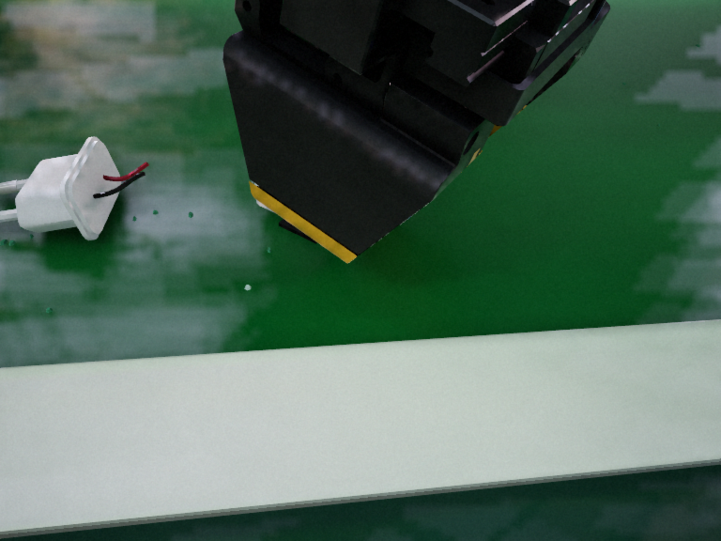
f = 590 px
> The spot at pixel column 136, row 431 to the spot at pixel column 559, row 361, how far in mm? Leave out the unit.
104
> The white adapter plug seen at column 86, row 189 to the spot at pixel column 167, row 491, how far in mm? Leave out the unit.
107
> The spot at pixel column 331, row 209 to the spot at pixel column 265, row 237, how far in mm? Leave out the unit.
60
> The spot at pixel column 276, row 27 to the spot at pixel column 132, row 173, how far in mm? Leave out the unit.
84
